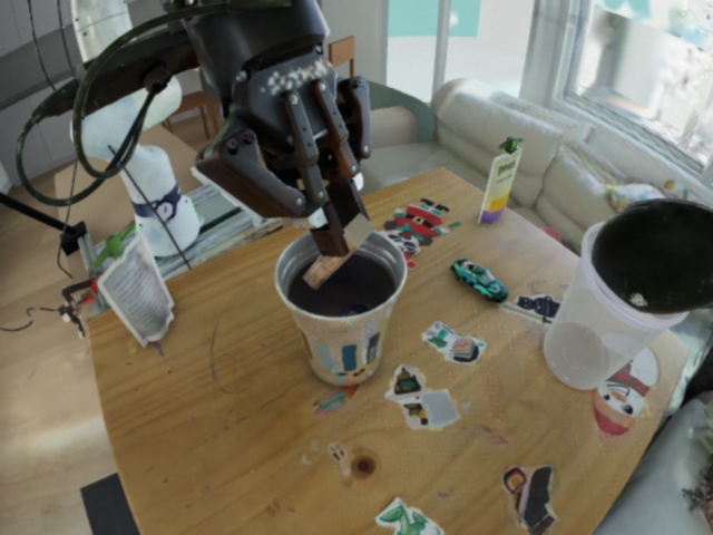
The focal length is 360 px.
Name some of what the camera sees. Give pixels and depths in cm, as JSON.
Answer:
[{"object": "clear plastic container", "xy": [591, 324], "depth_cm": 25.3}, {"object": "food pouch", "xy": [129, 283], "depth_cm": 30.6}]

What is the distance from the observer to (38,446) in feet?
3.266

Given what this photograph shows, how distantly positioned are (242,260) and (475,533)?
394 millimetres

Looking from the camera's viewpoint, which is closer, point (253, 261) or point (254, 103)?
point (254, 103)

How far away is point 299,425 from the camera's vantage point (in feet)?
0.973

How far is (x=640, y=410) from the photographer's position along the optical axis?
28.2 cm

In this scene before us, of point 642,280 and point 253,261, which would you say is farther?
point 253,261

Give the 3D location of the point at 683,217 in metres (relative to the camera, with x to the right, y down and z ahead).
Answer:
(0.186, -0.028, 0.146)

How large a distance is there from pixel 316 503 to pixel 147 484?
0.503 feet

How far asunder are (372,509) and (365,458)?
45 millimetres

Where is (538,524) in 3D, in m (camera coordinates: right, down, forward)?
(0.151, 0.213, 0.221)

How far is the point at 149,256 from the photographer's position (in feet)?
1.101

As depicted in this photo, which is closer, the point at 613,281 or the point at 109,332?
the point at 613,281

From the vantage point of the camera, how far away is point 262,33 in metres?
0.143

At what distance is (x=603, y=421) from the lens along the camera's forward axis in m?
0.281

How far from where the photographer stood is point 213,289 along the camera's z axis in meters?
0.411

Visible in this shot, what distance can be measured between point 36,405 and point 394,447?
5.915 ft

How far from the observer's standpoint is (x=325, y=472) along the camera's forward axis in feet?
0.874
